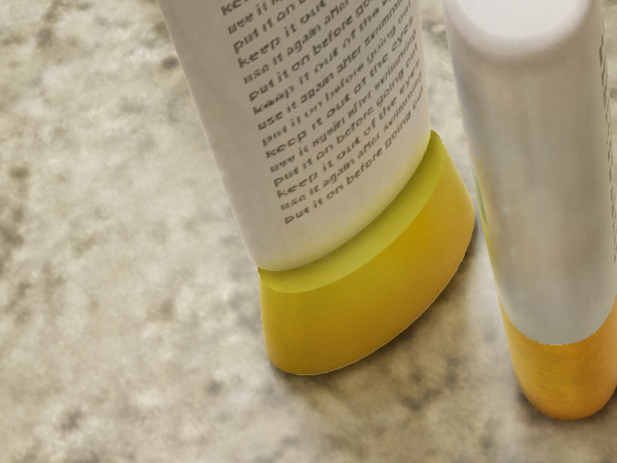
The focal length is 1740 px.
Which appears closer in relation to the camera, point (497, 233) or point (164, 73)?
point (497, 233)

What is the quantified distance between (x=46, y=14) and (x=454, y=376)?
14.8cm

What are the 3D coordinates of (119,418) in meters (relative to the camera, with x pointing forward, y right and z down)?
(0.361, -0.039, 0.039)

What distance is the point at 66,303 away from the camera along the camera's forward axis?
38.0 centimetres

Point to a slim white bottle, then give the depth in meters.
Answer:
[511,120], 0.260 meters

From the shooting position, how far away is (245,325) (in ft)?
1.209

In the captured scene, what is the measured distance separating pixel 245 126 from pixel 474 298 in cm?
8.3

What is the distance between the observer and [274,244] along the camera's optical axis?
33.1cm

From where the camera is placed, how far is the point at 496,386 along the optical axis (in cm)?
34.9

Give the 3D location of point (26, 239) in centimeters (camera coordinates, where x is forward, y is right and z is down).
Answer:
(39.2, -6.4, 0.2)

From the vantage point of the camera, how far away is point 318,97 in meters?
0.306

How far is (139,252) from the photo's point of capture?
38.4cm

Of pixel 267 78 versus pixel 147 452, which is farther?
pixel 147 452

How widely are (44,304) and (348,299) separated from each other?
77mm

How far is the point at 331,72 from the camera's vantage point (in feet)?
0.999

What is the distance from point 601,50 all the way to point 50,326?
16.0cm

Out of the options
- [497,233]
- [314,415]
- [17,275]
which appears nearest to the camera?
[497,233]

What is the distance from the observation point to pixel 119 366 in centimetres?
36.9
